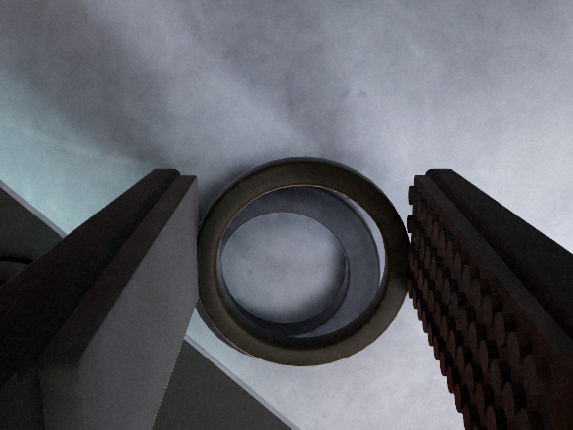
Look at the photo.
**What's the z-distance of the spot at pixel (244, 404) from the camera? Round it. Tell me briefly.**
Its depth is about 60 cm.

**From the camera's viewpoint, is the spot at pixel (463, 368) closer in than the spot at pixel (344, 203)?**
Yes.

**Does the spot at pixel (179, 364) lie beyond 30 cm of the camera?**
Yes.

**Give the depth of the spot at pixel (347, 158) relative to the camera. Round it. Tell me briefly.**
About 14 cm.

